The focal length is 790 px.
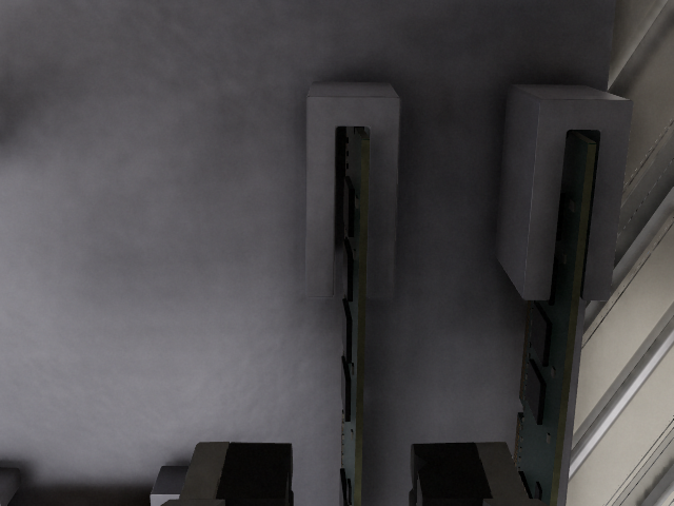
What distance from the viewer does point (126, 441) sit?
171 mm

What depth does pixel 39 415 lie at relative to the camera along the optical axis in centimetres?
17.0

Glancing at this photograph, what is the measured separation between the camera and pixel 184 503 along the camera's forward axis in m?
0.105

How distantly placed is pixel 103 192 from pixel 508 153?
7.8 centimetres

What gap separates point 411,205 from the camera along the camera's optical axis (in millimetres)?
156

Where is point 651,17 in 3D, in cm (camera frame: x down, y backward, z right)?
(-4.5, -15.1, 6.0)

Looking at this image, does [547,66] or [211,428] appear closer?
[547,66]

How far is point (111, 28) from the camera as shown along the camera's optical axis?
0.146 meters

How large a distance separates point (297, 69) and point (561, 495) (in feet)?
0.357

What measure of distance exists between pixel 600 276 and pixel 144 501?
110mm

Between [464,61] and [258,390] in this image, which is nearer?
[464,61]

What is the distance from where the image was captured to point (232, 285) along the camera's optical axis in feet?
0.527

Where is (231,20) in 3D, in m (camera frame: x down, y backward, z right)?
(-0.043, -0.145, -0.019)

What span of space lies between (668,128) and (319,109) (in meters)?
0.075

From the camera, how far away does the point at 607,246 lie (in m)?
0.132

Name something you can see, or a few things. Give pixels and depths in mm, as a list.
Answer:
- ram stick [352,347]: 142 mm

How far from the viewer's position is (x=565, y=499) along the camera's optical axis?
17.5cm
